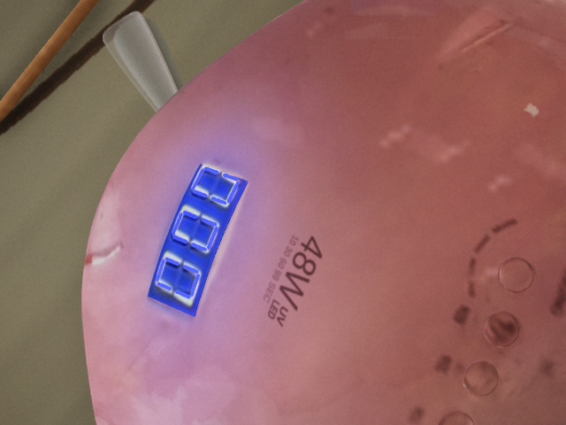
For the wooden manicure stick at (34, 70) and point (342, 29), which is farther from the camera? Answer: the wooden manicure stick at (34, 70)
Point (365, 320) — depth? Answer: 55.5 cm
Depth reading at point (468, 305)? Answer: 55.2 cm
